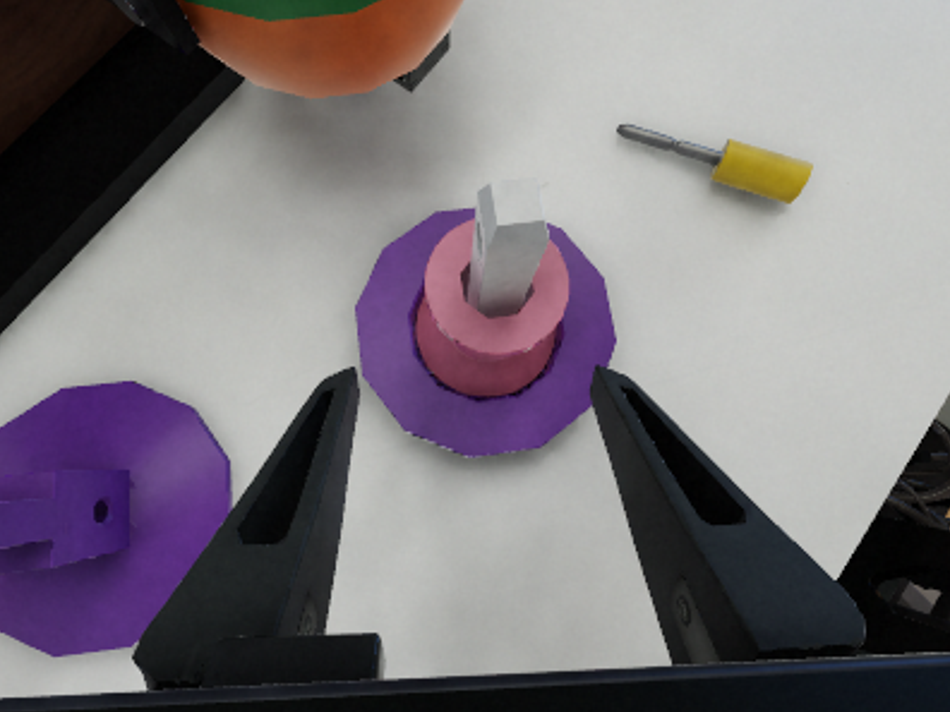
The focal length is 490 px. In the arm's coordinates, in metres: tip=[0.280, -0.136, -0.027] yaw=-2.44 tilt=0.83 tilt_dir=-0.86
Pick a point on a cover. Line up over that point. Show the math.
Cover: pixel (80, 571)
Where the gripper would land: (468, 413)
Error right in the picture ≈ -0.139 m
Error up in the picture ≈ -0.053 m
Picture right, in the arm's axes = (cos(yaw), sin(yaw)) = (cos(-2.44), sin(-2.44)) = (-0.764, -0.645)
Picture up, in the arm's axes = (-sin(yaw), cos(yaw)) = (0.645, -0.764)
Move = error right · picture right + error up · picture up = -0.139 · (-0.764, -0.645) + (-0.053) · (0.645, -0.764) = (0.072, 0.130) m
New position = tip + move = (0.280, -0.136) + (0.072, 0.130) = (0.352, -0.006) m
Distance to move = √(0.072² + 0.130²) = 0.149 m
Lined up before the move (within 0.02 m)? 0.149 ≥ 0.02, so no
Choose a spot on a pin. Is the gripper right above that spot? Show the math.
Pin: pixel (730, 161)
Where the gripper would land: (468, 413)
Error right in the picture ≈ 0.116 m
Error up in the picture ≈ 0.106 m
Picture right, in the arm's axes = (cos(yaw), sin(yaw)) = (cos(-2.44), sin(-2.44)) = (-0.764, -0.645)
Picture up, in the arm's axes = (-sin(yaw), cos(yaw)) = (0.645, -0.764)
Move = error right · picture right + error up · picture up = 0.116 · (-0.764, -0.645) + 0.106 · (0.645, -0.764) = (-0.020, -0.156) m
New position = tip + move = (0.280, -0.136) + (-0.020, -0.156) = (0.260, -0.292) m
Distance to move = √((-0.020)² + (-0.156)²) = 0.157 m
Lined up (within 0.02 m)? 0.157 ≥ 0.02, so no
